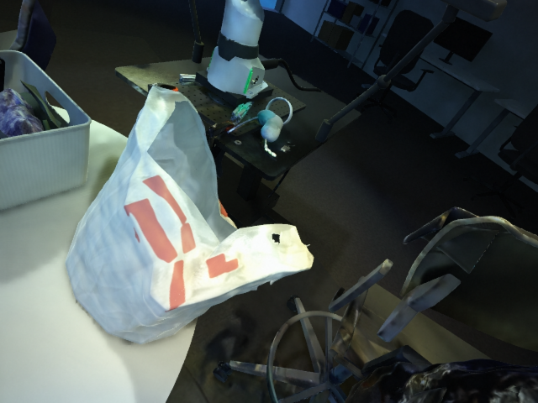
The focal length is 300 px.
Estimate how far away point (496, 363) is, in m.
0.390
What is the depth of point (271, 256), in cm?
44.1
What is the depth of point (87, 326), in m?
0.469
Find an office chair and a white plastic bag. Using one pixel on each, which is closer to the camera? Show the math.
Office chair: at (453, 269), depth ~ 46.5 cm
White plastic bag: at (134, 274), depth ~ 42.0 cm
Comparison: 42.0 < 46.5
Closer to the camera: white plastic bag
